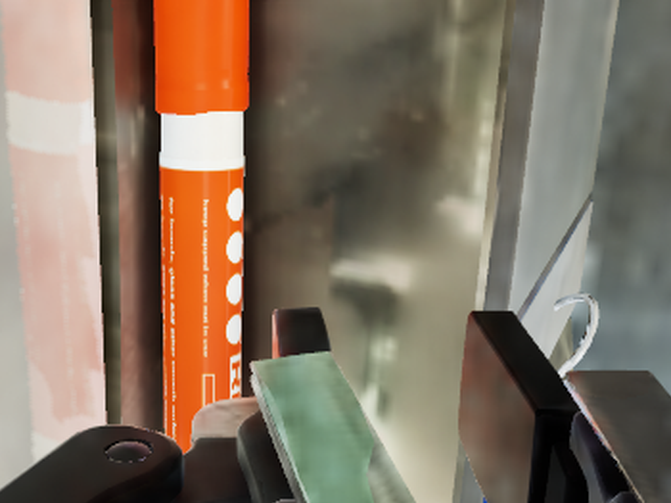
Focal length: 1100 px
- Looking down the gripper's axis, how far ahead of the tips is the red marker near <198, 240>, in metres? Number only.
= 0.048
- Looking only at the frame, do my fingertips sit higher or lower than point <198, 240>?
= Lower
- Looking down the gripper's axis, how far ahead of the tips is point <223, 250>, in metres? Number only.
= 0.048
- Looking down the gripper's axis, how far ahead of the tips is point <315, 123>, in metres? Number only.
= 0.052
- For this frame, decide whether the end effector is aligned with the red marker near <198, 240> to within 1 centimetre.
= No
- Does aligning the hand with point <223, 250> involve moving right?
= No
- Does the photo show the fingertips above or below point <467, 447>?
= Above
